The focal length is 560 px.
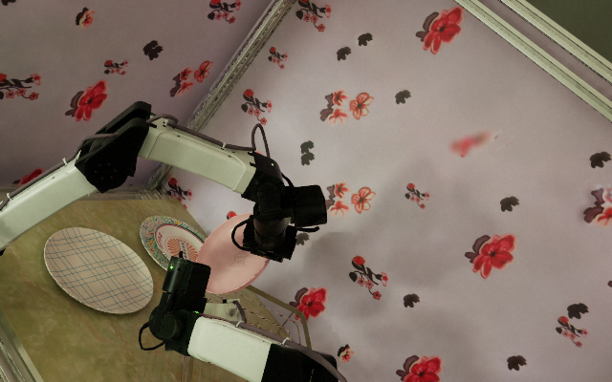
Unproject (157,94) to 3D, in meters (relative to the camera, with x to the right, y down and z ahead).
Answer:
(-0.388, -0.254, 1.459)

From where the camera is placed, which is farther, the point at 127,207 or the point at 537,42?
the point at 127,207

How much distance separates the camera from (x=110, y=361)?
1051 millimetres

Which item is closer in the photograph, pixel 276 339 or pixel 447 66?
pixel 276 339

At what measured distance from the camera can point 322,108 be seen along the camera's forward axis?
4.856 feet

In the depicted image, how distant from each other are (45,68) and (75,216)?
0.35 m

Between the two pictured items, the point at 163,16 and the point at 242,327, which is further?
the point at 163,16

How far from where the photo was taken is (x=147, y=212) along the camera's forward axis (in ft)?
5.01

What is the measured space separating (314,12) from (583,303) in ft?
3.16

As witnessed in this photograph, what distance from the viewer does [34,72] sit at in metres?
1.16

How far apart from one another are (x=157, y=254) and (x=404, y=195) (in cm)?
63.1

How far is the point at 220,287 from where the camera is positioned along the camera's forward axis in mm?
1154

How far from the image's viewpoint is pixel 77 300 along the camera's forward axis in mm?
1097

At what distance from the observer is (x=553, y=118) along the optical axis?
1.22 metres

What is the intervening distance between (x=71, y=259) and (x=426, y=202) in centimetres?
81.5

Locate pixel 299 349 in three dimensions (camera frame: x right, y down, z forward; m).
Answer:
(-0.007, 0.187, 0.661)

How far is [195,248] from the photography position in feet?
4.99
